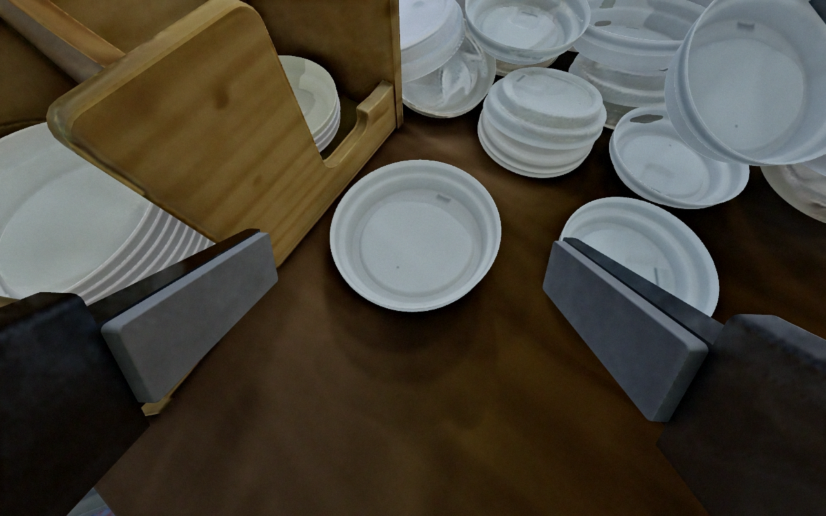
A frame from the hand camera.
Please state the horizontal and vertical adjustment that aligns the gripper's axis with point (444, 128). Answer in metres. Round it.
0.02 to the right, 0.04 up
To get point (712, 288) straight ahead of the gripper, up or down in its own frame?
down
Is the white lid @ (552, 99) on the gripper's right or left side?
right
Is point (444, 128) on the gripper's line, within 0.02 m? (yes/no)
No
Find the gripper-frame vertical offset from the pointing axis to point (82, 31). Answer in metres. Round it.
0.07 up
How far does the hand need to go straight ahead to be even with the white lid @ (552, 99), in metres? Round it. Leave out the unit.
0.12
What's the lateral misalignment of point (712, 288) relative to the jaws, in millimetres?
158 to the right
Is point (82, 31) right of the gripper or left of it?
left
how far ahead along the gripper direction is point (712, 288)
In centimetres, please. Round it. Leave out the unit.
5
